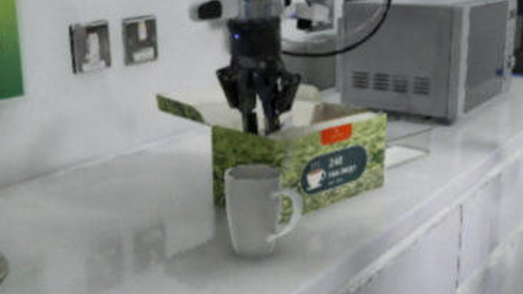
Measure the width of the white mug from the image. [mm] approximately 94 mm
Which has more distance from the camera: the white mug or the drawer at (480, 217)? the drawer
